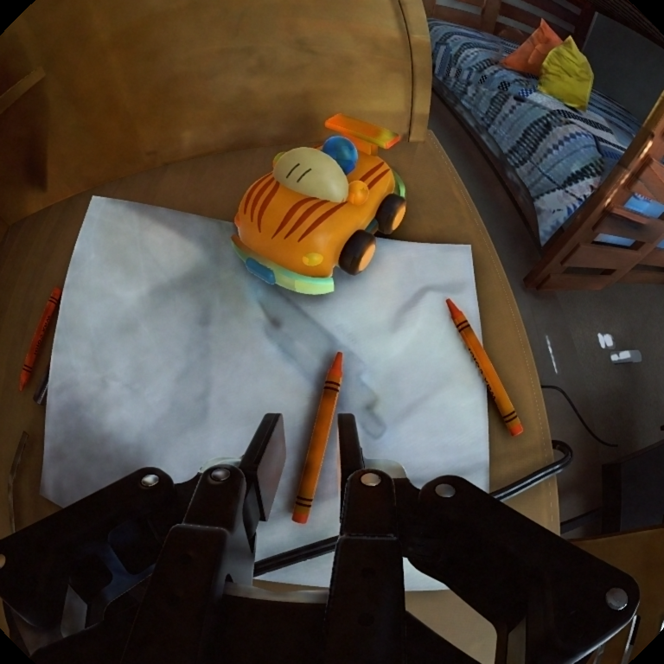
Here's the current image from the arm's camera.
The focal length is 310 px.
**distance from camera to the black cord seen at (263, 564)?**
10.9 centimetres

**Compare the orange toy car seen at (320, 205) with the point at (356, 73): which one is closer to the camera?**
The orange toy car seen at (320, 205)

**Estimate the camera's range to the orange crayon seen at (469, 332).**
16.6 centimetres

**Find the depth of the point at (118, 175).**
24.1 centimetres

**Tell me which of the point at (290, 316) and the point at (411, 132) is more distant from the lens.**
The point at (411, 132)

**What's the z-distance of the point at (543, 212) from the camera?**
84.4 centimetres

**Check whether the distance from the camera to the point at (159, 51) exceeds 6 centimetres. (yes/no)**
Yes

